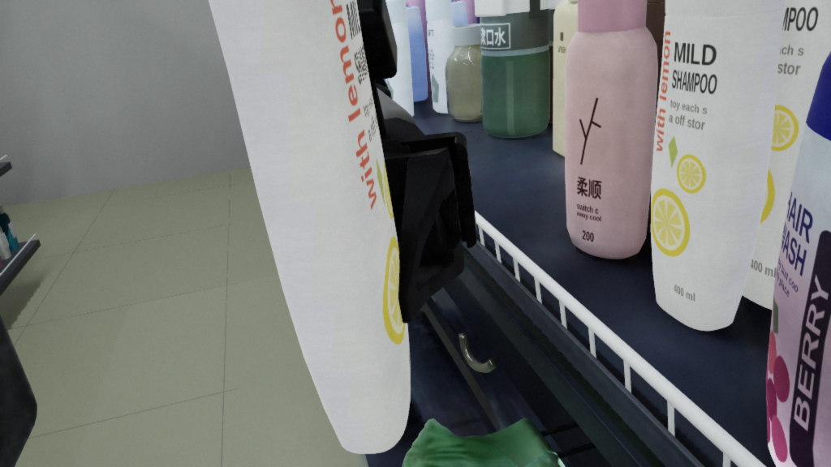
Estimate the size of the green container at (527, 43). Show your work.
True span ≈ 14.6 cm
Edge pixels: (514, 13), (516, 137)
Span in the image = √((516 - 514)² + (137 - 13)²) = 124 px
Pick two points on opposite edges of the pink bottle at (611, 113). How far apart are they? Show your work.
True span ≈ 14.8 cm
Edge pixels: (611, 32), (611, 258)
Span in the image = 258 - 32 = 226 px
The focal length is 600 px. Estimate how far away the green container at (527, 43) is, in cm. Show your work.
Depth = focal length × true span / span in the image = 600 × 14.6 / 124 = 70.6 cm
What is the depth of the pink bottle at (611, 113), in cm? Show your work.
Depth = focal length × true span / span in the image = 600 × 14.8 / 226 = 39.3 cm
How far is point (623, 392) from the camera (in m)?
0.27
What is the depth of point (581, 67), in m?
0.38
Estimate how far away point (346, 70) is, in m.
0.19
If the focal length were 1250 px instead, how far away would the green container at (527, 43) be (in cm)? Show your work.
Depth = focal length × true span / span in the image = 1250 × 14.6 / 124 = 147.2 cm
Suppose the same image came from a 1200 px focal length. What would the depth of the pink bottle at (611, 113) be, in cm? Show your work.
Depth = focal length × true span / span in the image = 1200 × 14.8 / 226 = 78.6 cm
